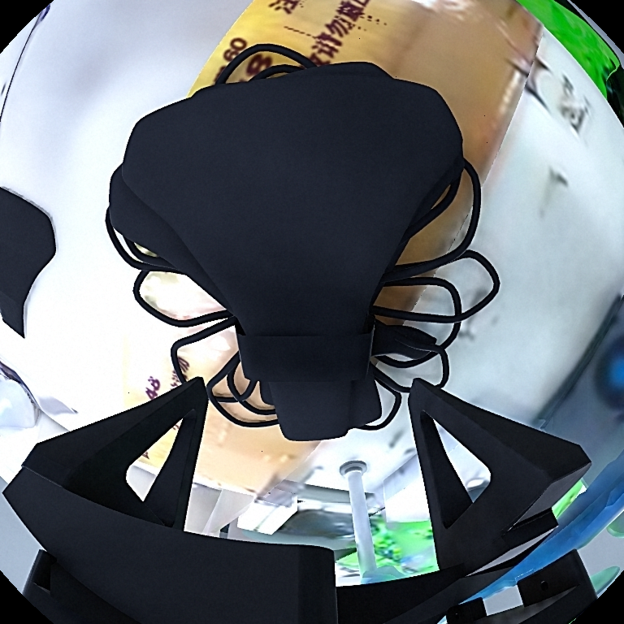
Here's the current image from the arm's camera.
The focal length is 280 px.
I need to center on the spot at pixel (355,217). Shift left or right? With the gripper as reference, the spot at pixel (355,217) sits to the right.
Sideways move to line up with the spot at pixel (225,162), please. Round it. To line the gripper up with the spot at pixel (225,162), it needs to move 3 centimetres left.
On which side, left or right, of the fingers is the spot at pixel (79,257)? The side of the gripper that the spot at pixel (79,257) is on is the left.
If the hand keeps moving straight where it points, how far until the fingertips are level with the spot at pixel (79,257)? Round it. For the fingertips to be even with the spot at pixel (79,257), the arm must advance 8 centimetres.
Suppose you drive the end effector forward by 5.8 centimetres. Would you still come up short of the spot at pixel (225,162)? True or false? False.
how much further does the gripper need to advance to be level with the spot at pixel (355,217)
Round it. The approach depth from the fingertips to the spot at pixel (355,217) is about 3 centimetres.
